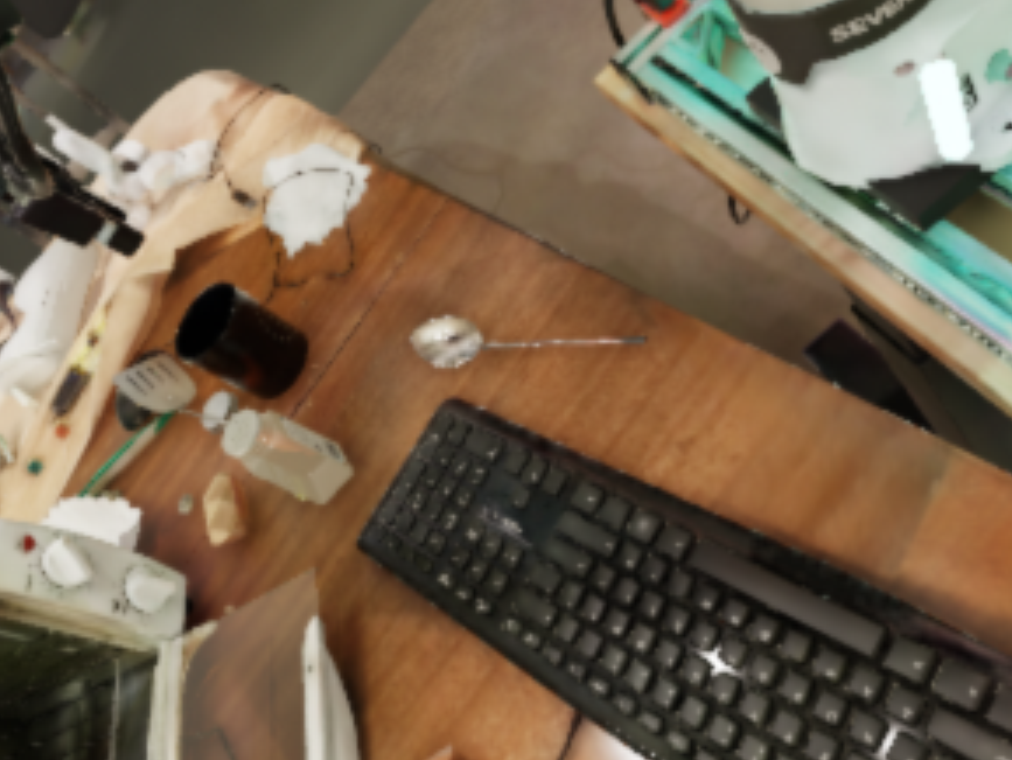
Depth to the black keyboard at pixel (688, 625), please. In centimetres, please.
Answer: Somewhere near 51.5 cm.
What's the z-distance of the black cup at pixel (232, 327) from the camera, in centimetres?
Answer: That's 80.9 cm.
How far is the black cup at pixel (232, 327) from the black keyboard at pixel (688, 625), in centimetres?
Answer: Looks like 47.9 cm.
Jaw opening for the black cup at pixel (232, 327), in centimetres?
Answer: Probably around 7.9 cm.
If you measured the black cup at pixel (232, 327) with a tape, what would you get along its longest side, in centimetres?
Answer: That's around 12.6 cm.
